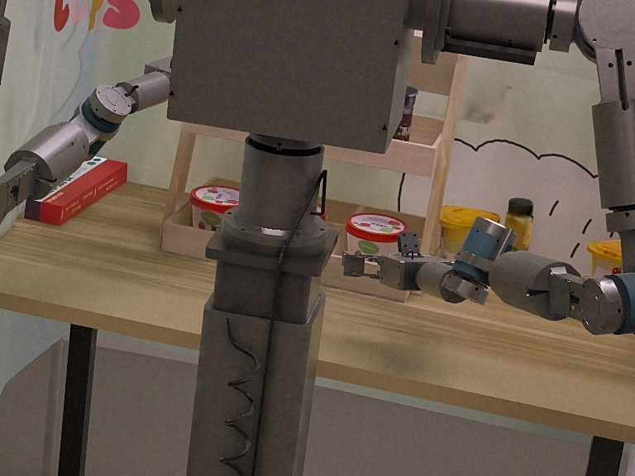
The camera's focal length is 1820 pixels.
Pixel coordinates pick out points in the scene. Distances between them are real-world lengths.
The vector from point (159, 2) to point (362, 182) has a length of 3.1 ft.
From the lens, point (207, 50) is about 7.1 ft away.
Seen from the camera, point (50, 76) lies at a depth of 9.5 ft.
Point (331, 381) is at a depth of 10.5 ft.
